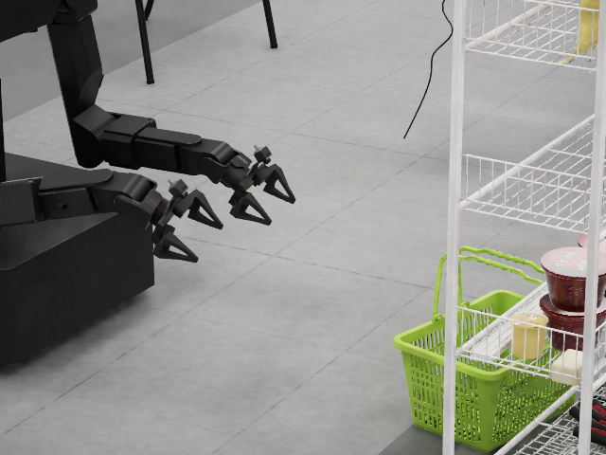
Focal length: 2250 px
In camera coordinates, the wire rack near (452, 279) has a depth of 3.7 metres.
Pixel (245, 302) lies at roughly 5.0 metres from the camera.
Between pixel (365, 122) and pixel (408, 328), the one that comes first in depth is pixel (408, 328).
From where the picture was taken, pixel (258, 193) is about 5.6 metres away.
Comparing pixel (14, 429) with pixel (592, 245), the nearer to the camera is pixel (592, 245).
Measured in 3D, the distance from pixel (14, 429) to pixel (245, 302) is 0.8 metres.
